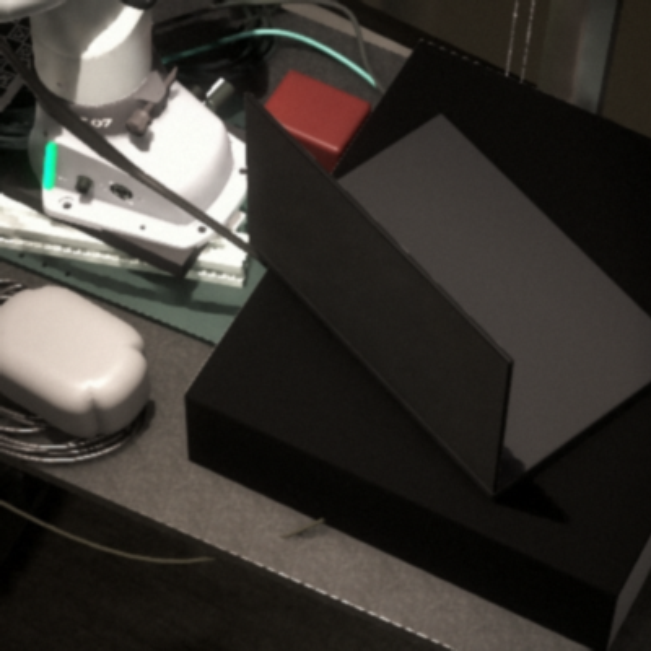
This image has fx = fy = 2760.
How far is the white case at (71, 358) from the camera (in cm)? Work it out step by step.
Real size ~ 11.5 cm
Edges: (37, 414), (101, 309)
Size in pixels = sqrt((101 - 37)**2 + (414 - 309)**2) = 123 px
Depth = focal length * real size / size in pixels = 2760 * 11.5 / 123 = 258.0 cm
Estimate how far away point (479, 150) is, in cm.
266.3
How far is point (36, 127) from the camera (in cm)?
265.7
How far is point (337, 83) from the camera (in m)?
2.864
